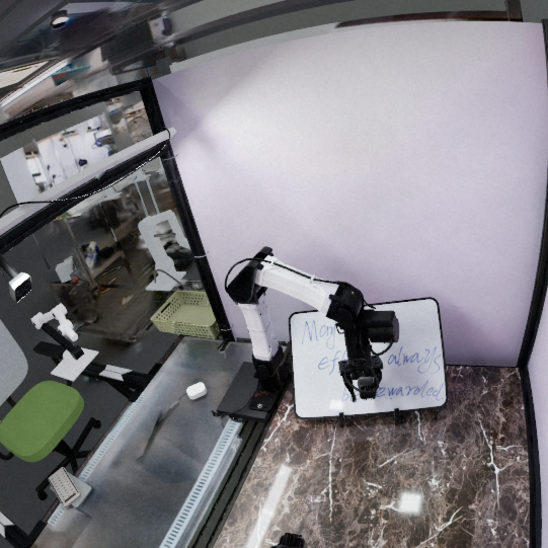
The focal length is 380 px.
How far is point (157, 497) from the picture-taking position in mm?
856

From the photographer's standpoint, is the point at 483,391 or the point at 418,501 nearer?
the point at 418,501

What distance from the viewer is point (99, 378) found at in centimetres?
134.3

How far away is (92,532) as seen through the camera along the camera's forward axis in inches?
30.33

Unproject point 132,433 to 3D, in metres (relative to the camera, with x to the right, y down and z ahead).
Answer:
(-0.444, 0.496, 1.071)

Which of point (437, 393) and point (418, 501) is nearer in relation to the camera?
point (418, 501)

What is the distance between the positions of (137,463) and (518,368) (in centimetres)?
116.2

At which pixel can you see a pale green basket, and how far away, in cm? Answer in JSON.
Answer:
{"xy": [192, 316], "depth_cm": 156.6}

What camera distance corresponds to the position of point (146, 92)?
94.0cm

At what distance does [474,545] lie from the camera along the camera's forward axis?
58.8 cm

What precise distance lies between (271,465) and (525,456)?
0.652 meters

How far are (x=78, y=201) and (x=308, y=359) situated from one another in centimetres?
70.6

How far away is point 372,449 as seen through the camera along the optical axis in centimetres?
87.9

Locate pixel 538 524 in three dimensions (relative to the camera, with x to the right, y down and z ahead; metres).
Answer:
(0.603, 0.553, 0.586)

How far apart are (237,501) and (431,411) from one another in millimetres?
560

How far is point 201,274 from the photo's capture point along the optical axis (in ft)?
4.065

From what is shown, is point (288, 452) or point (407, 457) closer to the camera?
point (407, 457)

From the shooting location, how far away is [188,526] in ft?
2.538
